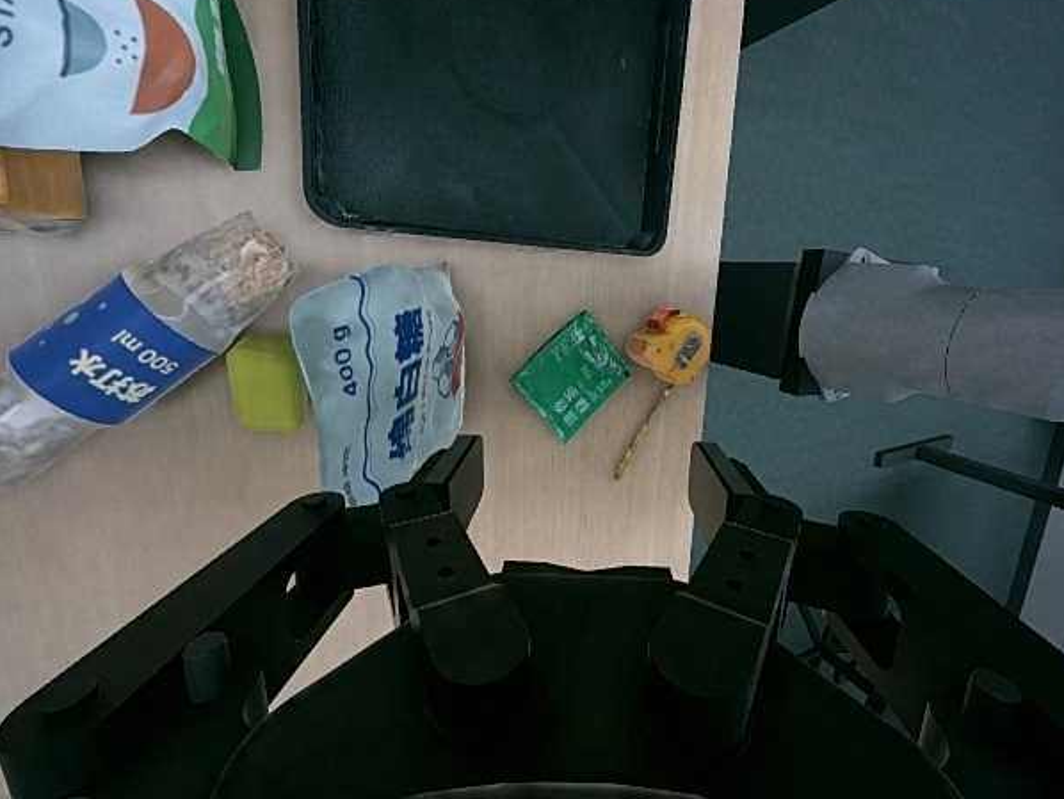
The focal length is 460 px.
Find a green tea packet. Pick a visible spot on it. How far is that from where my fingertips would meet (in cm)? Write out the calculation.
Where the fingertips would meet: at (585, 467), depth ≈ 15.2 cm
Green tea packet: at (575, 356), depth ≈ 42.1 cm
Forward = object depth − fingertip depth = 42.1 − 15.2 = 26.9 cm
Right of the fingertips ≈ 0.2 cm
Down from the fingertips ≈ -4.5 cm
Straight-line distance = √(forward² + right² + down²) = √(26.9² + 0.2² + (-4.5)²) = 27.3 cm
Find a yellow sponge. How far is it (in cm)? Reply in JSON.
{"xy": [276, 385], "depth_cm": 26.6}
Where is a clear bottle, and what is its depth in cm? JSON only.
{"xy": [6, 415], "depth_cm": 23.1}
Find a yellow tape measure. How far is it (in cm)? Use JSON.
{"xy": [666, 342], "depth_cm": 42.7}
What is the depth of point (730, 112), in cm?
44.9
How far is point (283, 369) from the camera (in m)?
0.267
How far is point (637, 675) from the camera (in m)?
0.061
